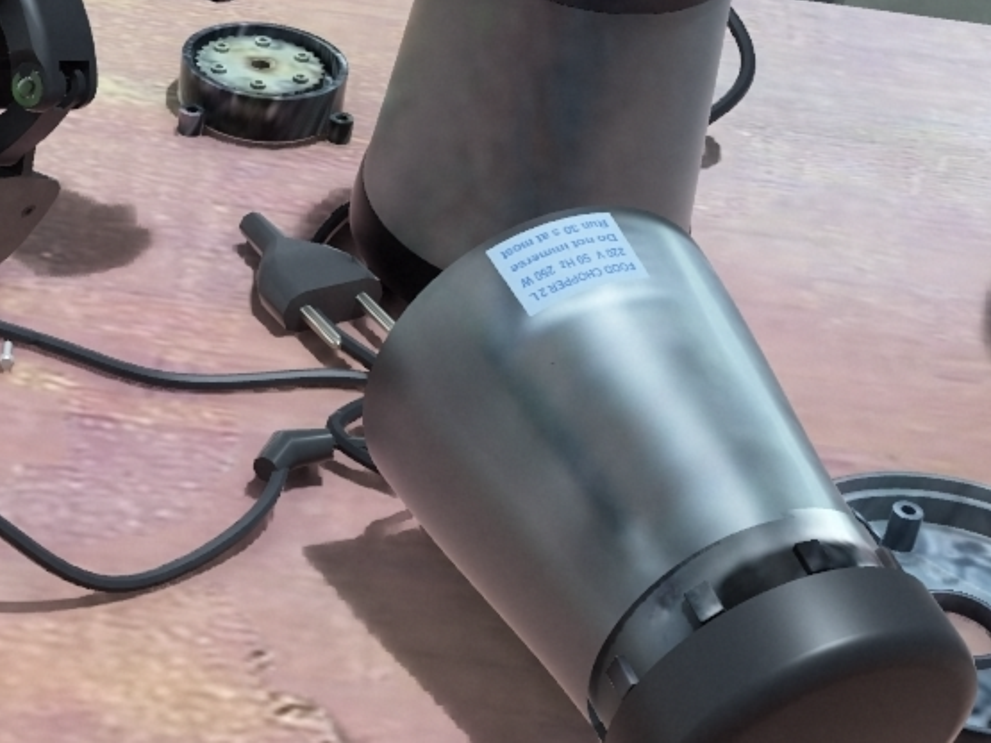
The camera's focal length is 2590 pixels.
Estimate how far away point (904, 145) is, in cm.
89.8
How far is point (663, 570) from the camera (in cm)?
56.0
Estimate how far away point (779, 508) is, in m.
0.57
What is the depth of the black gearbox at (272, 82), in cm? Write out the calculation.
Physical size ~ 5.5 cm
Edge pixels: (178, 80), (346, 84)
Apparent size = sqrt((346 - 178)**2 + (84 - 80)**2) = 168 px
Distance = focal length * physical size / apparent size = 2590 * 5.5 / 168 = 84.8 cm
